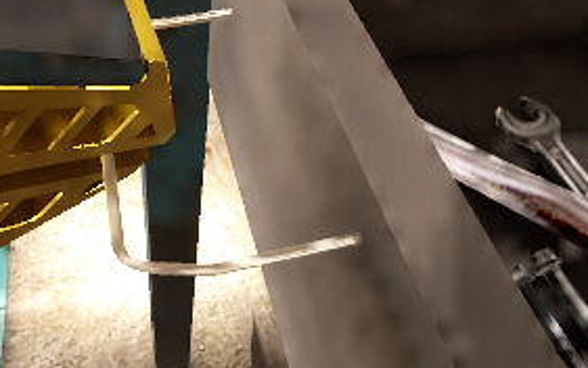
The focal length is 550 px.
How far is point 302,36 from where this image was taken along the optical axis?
10.2 centimetres

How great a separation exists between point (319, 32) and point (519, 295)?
0.057 metres

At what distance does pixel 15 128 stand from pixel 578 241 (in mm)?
151

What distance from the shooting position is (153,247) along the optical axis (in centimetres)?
46.5

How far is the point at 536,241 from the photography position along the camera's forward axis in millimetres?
172

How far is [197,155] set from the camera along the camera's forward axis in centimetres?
38.0

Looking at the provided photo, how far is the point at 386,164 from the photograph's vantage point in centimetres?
8.7

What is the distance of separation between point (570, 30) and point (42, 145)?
0.222 metres

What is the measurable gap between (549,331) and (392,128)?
87 millimetres

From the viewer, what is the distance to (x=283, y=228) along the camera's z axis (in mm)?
133

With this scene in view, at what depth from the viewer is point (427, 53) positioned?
0.216 meters

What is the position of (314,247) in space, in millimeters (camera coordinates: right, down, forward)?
(3, 10, 89)

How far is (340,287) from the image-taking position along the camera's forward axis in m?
0.103

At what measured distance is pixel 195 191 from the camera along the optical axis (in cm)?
41.5

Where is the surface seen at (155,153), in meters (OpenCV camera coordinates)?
(-0.094, -0.022, 0.364)

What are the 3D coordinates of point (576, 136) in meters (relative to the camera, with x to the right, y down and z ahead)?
(0.100, -0.018, 0.202)
